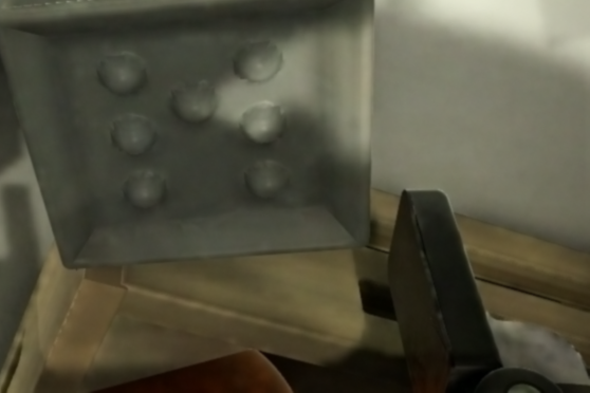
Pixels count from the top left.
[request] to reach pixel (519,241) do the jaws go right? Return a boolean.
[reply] true
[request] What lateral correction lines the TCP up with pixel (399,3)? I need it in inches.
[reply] 1.8 right
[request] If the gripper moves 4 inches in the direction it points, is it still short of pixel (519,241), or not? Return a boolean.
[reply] false
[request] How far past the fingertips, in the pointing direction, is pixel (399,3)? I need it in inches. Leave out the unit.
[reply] 1.7
